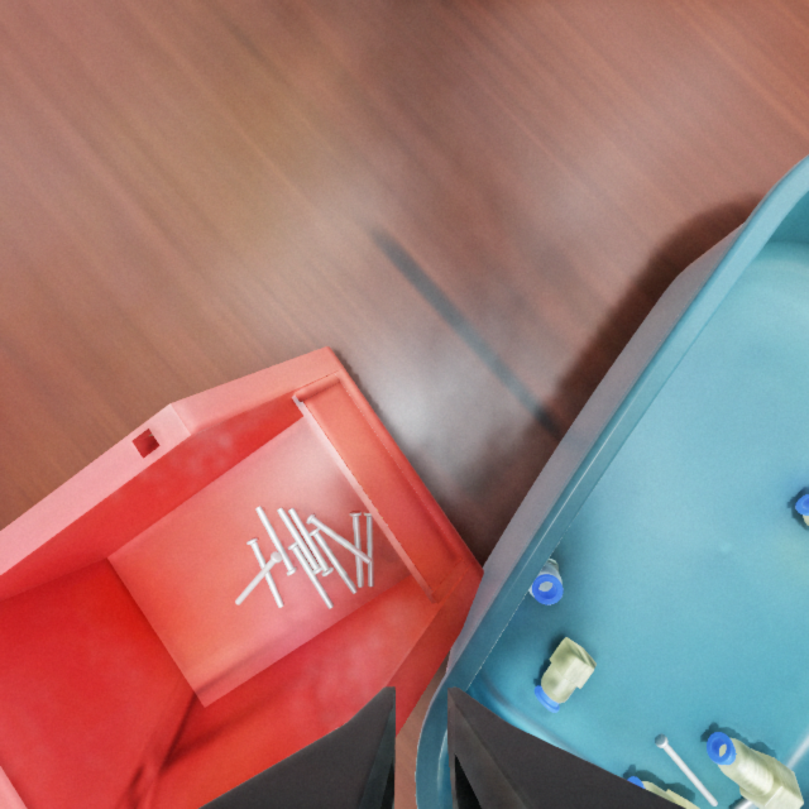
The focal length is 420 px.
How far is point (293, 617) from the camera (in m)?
0.183
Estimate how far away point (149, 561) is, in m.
0.190
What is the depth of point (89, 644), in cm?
16.6
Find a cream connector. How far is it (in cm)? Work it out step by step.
Position in the image: (756, 783)
Endpoints: (740, 791), (768, 754)
Apparent size = √((768 − 740)² + (791 − 754)²) = 46 px
Actual size ≈ 1.7 cm
Distance = focal length × actual size / apparent size = 420 × 1.7 / 46 = 15.5 cm
